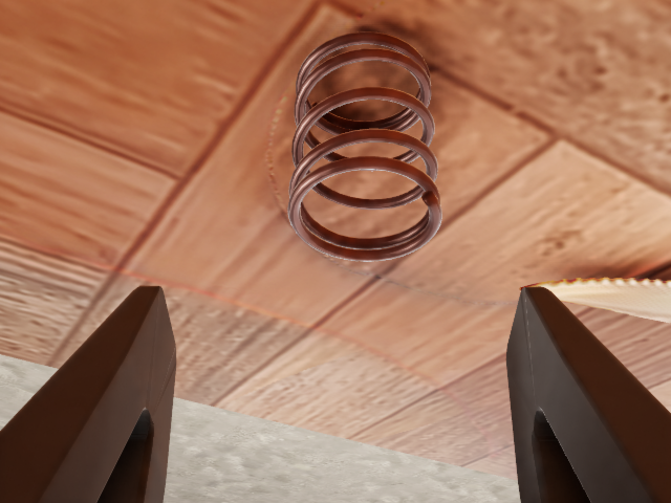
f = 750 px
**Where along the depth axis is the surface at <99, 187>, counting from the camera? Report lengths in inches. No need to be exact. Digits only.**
6

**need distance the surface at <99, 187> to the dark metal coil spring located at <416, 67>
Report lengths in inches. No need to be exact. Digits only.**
3

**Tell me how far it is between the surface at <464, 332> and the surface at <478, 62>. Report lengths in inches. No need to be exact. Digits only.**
4

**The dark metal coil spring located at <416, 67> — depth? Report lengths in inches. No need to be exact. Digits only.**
4

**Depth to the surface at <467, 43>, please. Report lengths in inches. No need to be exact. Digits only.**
5

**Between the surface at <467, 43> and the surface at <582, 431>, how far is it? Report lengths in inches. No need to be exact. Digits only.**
3

